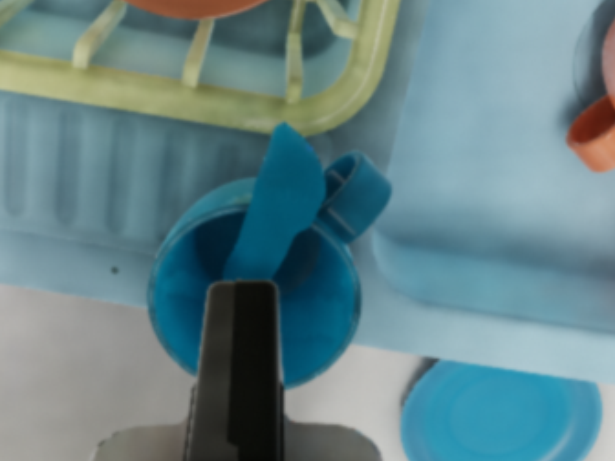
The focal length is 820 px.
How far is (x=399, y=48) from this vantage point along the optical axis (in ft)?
0.79

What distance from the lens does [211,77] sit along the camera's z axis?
255 millimetres

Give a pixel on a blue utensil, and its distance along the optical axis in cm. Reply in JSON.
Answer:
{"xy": [280, 174], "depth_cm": 18.7}

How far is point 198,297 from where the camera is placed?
25.3cm

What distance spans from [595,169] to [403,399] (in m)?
0.17

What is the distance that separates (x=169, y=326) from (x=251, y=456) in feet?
0.45

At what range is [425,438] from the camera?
16.28 inches

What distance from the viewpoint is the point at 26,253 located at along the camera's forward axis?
0.26 metres

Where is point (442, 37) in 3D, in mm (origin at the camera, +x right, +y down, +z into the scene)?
(48, -69, 299)

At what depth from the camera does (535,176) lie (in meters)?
0.32

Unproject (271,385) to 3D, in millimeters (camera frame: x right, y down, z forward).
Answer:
(-5, 20, 107)

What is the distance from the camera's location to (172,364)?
39.8 centimetres

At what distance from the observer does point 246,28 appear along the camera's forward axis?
0.965 feet

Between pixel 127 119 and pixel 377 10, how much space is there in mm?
80
